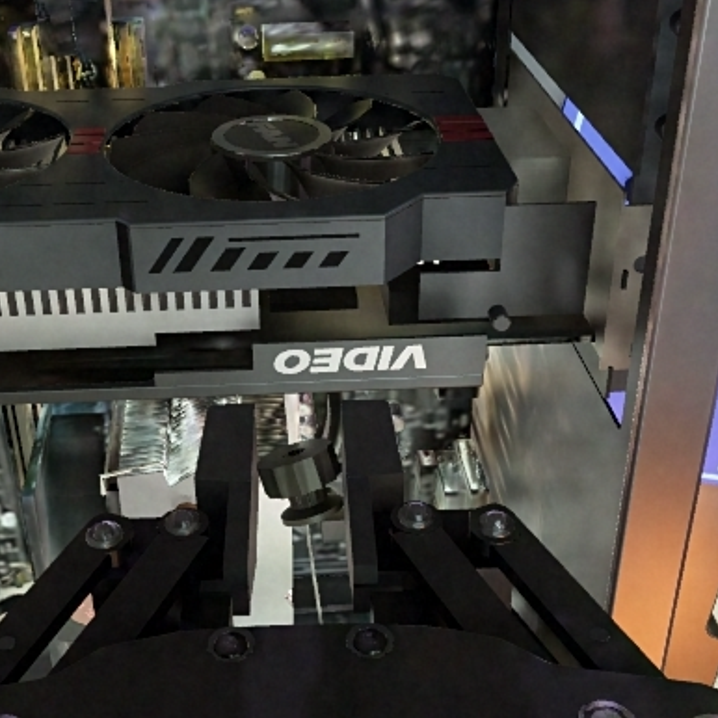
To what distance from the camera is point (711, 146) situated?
16.4 centimetres

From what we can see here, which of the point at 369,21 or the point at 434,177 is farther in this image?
the point at 369,21

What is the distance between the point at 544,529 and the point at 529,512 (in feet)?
0.050

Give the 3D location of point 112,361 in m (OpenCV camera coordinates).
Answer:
(-0.052, 0.001, 0.233)

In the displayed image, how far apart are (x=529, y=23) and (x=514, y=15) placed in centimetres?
1.6

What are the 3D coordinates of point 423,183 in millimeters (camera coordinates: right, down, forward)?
(13, -37, 232)

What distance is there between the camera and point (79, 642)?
0.417ft

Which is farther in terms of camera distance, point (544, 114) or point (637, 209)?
point (544, 114)

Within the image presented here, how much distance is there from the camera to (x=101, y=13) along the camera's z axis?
28.4 centimetres

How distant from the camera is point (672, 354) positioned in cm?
18.3

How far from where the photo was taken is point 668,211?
0.169m

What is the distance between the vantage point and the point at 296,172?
0.808ft

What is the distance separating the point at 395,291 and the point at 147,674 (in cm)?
13.8

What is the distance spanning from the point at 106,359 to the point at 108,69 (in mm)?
99

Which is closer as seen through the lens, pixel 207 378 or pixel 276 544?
pixel 207 378

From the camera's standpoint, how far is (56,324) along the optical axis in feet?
0.748

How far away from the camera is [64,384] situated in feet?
0.738

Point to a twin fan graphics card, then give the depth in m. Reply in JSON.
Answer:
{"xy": [183, 199], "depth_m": 0.224}
